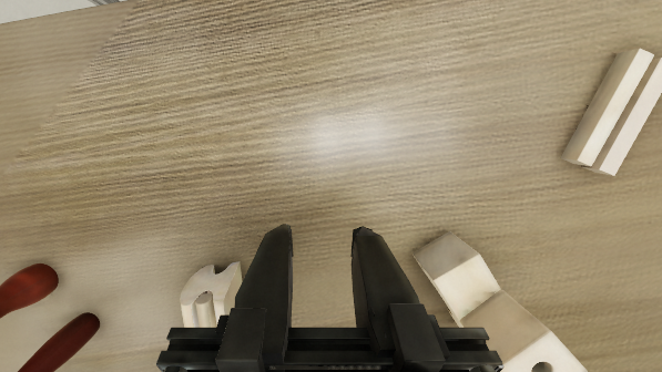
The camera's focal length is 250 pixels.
[request] Is the arm lined up on the spot at pixel x=200, y=281, give or take 4 cm? Answer yes or no.
[reply] No.
[request] Which direction and how far sideways to align the fingertips with the wooden bar seen at x=596, y=112? (Unit: cm) Positive means left.
[reply] -16.6
[request] Side offset from my fingertips to the square wooden stick seen at x=631, y=124? (Unit: cm) Use signs: + is left.
[reply] -18.3
[request] What lateral offset do the fingertips have to make up to be aligned with the spot at pixel x=530, y=203? (Unit: cm) Positive means left.
[reply] -14.0
[request] How far forward, along the gripper's axis, is the square wooden stick seen at x=631, y=124 from the tips of the jaws? (Unit: cm)
[reply] 5.8
